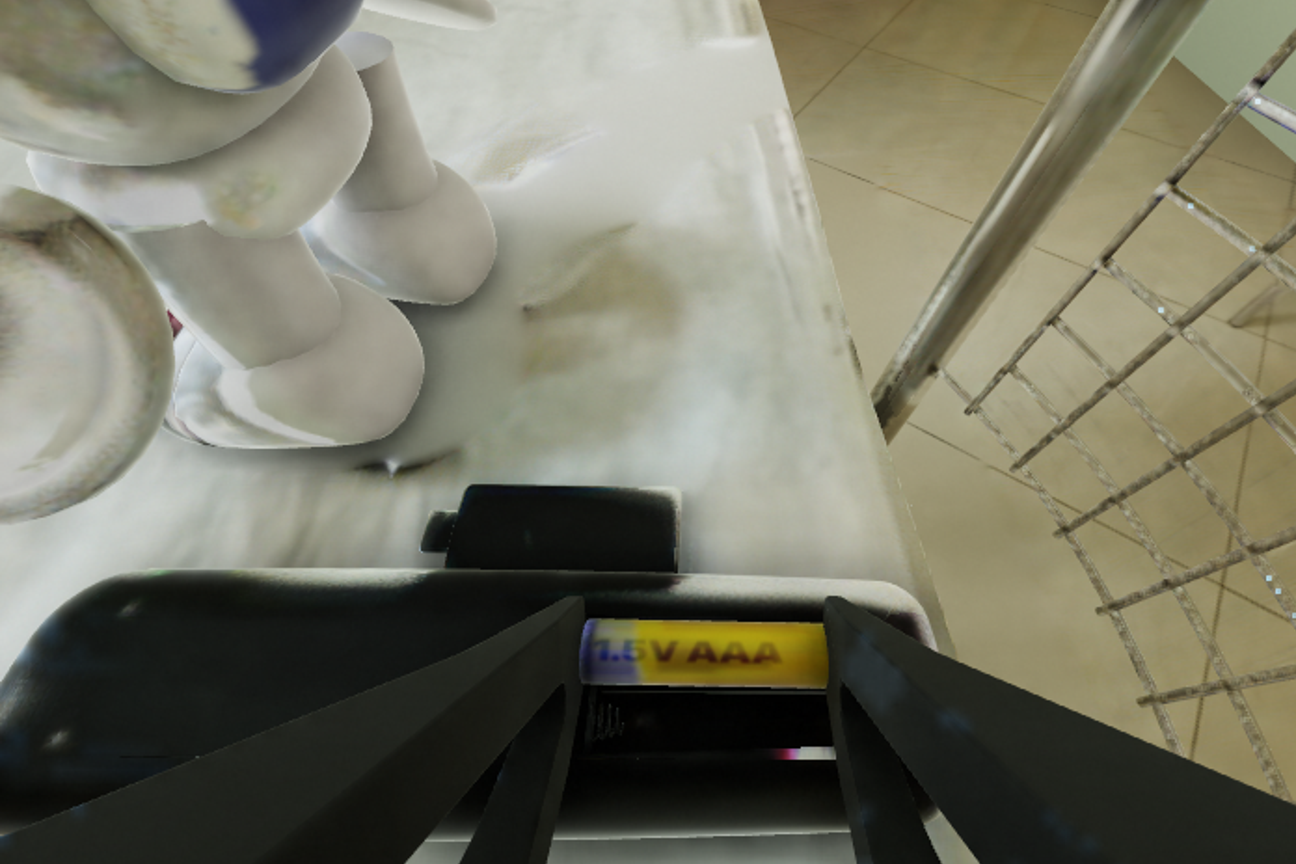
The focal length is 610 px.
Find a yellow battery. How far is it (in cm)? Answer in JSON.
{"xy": [607, 645], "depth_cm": 10.3}
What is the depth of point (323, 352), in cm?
14.1
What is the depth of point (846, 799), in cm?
8.9
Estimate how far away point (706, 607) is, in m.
0.117
